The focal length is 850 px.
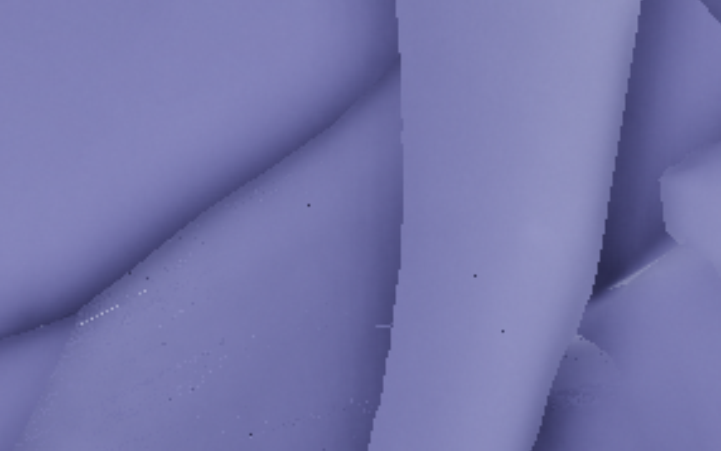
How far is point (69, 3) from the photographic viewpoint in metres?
0.043

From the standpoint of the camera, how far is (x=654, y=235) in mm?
31

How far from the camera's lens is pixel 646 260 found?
0.030 metres

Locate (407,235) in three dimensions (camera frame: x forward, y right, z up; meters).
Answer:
(0.018, 0.001, 0.000)

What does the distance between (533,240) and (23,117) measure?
2.9cm

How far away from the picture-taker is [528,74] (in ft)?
0.080

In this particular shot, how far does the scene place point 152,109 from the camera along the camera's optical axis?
0.153 feet

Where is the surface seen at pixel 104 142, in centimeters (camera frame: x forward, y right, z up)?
(4.6, -1.4, 0.5)

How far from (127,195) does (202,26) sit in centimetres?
1.0

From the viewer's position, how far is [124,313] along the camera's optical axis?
43 millimetres

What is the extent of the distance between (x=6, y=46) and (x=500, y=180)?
0.097 feet

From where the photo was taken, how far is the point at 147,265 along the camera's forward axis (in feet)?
0.154

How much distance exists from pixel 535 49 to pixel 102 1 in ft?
0.090

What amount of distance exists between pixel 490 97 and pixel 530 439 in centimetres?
1.0

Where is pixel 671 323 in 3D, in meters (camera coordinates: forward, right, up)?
(0.025, 0.009, -0.003)

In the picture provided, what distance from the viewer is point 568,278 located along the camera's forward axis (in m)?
0.028

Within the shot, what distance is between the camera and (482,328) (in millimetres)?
22
